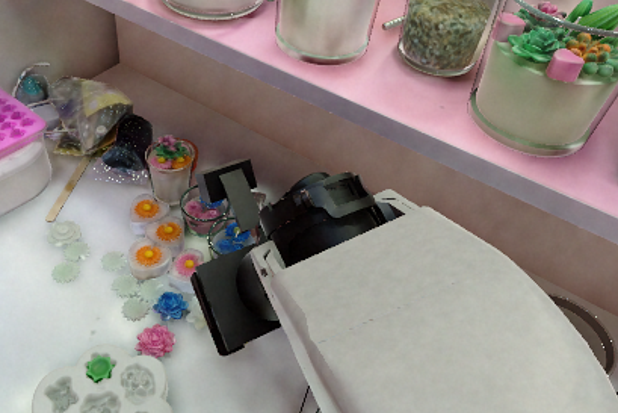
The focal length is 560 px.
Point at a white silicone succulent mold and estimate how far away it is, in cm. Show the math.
Position in the image: (97, 404)
Edges: (35, 390), (167, 390)
Span in the image = 167 - 35 = 132 px
True span ≈ 11.2 cm
Distance from the camera = focal length · true span / span in the image = 560 · 11.2 / 132 = 47.5 cm
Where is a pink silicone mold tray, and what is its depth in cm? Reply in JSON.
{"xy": [26, 124], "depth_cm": 66.2}
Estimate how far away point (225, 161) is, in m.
0.746
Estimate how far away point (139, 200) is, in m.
0.661
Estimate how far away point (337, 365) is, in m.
0.205
